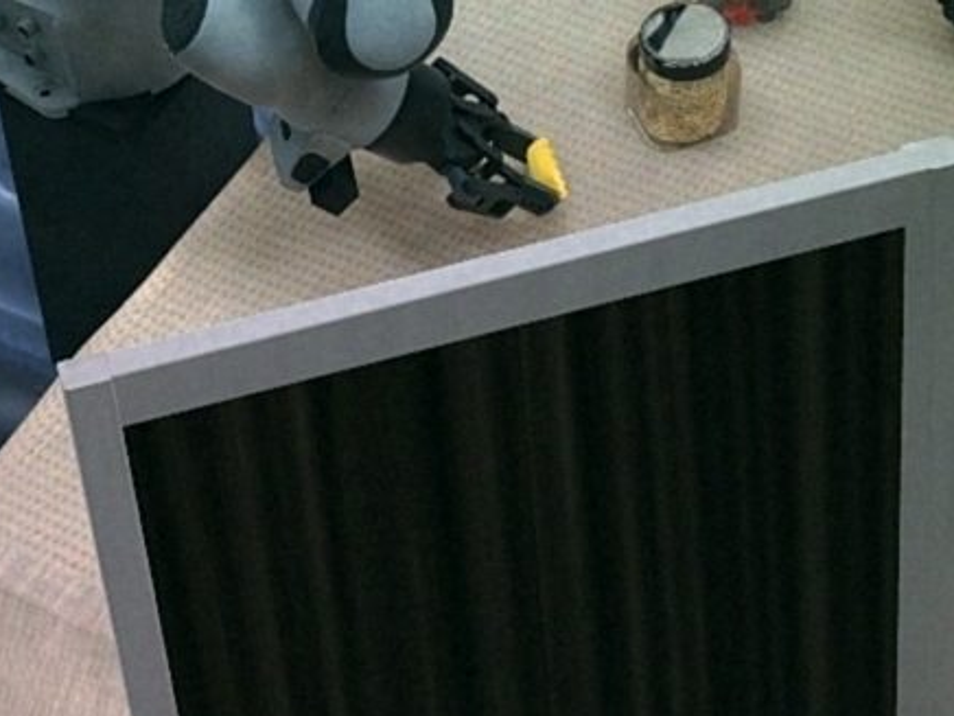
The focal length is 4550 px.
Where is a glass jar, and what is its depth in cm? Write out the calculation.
Pixel: (659, 125)
Edges: (623, 93), (741, 93)
Apparent size = 741 - 623 = 118 px
True size ≈ 9.1 cm
Depth = focal length × true size / apparent size = 4550 × 9.1 / 118 = 350.9 cm
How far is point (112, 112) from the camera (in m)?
3.473
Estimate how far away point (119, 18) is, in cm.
343.6
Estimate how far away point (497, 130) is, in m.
3.353
